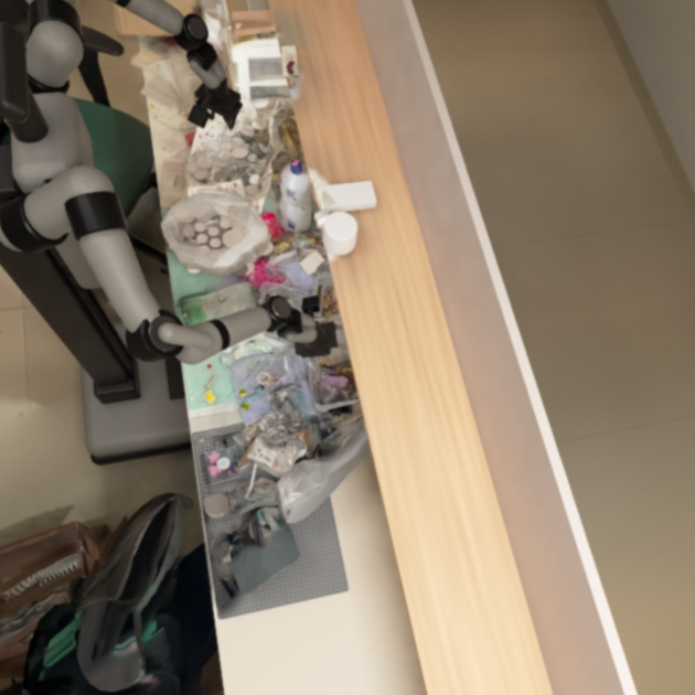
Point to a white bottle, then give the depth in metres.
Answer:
(296, 193), 1.665 metres

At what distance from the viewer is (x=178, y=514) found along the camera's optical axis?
163.6 centimetres

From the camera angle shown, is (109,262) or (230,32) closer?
(109,262)

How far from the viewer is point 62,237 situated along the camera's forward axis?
46.83 inches

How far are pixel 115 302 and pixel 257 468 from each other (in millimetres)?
578

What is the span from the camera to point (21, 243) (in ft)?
3.802

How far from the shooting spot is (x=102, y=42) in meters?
2.138

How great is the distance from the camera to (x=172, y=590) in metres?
1.623

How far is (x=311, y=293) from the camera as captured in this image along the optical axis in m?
1.740

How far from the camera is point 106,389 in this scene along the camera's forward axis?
2.064 meters

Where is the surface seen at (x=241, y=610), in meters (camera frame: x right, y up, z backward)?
(-0.241, -0.594, -1.381)

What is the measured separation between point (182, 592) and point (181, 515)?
20.6 cm

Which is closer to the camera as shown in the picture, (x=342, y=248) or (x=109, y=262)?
(x=109, y=262)

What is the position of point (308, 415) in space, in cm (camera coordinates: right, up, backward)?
(-9.9, -17.6, -158.9)

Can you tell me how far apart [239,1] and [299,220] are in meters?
0.598

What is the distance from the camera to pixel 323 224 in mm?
1360

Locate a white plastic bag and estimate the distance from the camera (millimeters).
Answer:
[257, 239], 1688 millimeters

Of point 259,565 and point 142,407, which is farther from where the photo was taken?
point 142,407

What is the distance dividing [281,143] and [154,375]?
2.892ft
